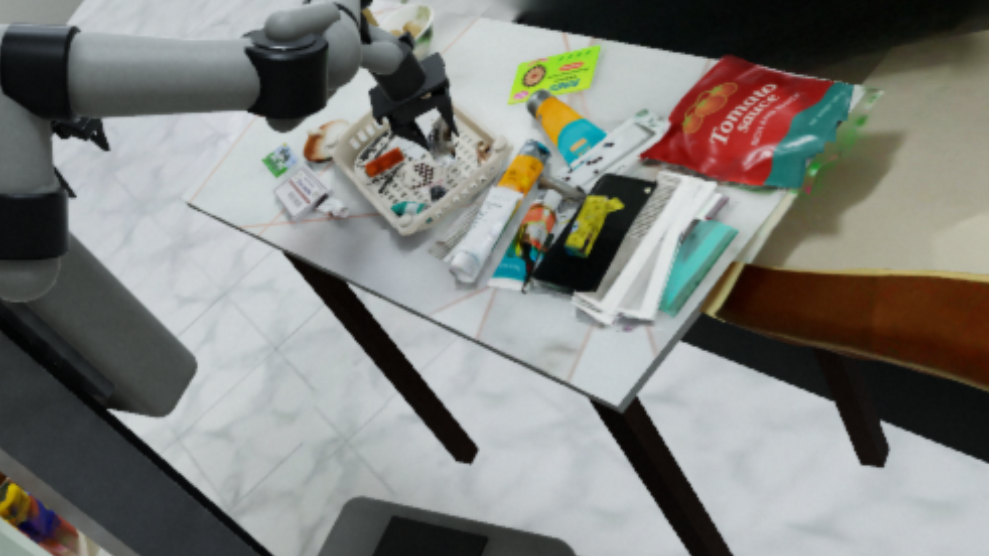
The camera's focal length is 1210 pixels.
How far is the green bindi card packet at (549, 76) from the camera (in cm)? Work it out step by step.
True size ~ 12.0 cm
Opposite edges: (511, 85), (596, 66)
Apparent size = sqrt((596 - 511)**2 + (85 - 66)**2) = 87 px
Depth = focal length * true size / apparent size = 1210 * 12.0 / 87 = 166.9 cm
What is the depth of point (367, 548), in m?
2.052
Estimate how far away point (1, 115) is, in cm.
110.5
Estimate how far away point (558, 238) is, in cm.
139.6
